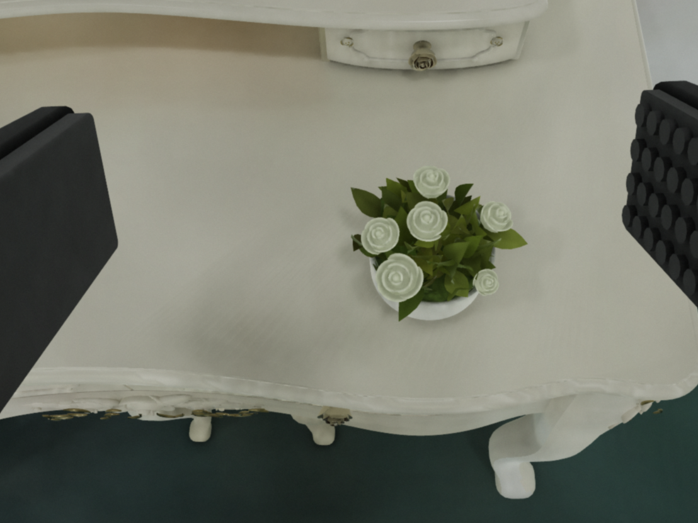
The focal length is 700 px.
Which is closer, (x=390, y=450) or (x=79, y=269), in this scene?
(x=79, y=269)

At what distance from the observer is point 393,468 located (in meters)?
1.255

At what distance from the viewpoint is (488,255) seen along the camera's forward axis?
48.0 centimetres

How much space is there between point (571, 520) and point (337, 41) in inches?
37.57

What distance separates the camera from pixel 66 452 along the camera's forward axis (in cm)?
128.1

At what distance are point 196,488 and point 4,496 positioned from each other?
0.340m

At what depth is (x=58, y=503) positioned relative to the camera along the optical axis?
124.9cm

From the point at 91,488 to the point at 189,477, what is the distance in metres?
0.174

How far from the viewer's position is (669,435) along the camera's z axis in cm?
126.4

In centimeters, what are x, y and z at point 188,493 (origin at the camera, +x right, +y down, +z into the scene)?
(-28.2, 40.9, 124.9)

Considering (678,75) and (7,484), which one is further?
(7,484)

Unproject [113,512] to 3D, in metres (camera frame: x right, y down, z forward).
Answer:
(-0.412, 0.439, 1.241)

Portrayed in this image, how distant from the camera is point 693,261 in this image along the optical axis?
0.082 m

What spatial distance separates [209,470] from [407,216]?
0.952 meters

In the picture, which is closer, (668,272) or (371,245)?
(668,272)

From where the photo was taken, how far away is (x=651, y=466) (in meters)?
1.244

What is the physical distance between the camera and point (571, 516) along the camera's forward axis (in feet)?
3.994
